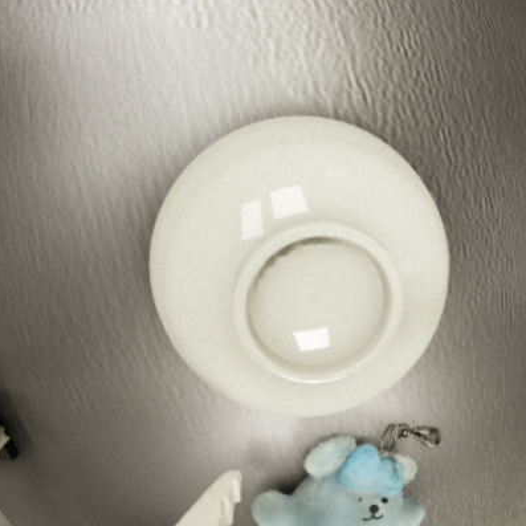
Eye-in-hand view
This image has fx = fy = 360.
The axial distance from the jaws to the surface at 45,333 is two inches.
The gripper's vertical error to the white bowl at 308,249, expressed in its own frame, is three inches up.
Along the gripper's own axes, the surface at 498,496 is offset from the fingertips by seven inches right, five inches down and three inches forward.
Distance from the claw tips to the light blue doll is estimated at two inches.
To bring the tool in line with the surface at 45,333, nudge it left.
